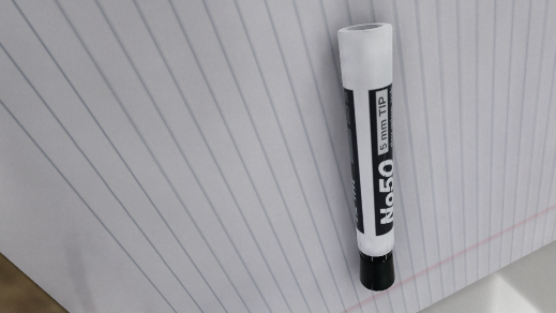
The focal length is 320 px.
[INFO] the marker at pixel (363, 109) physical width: 16mm
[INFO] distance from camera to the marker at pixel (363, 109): 110mm
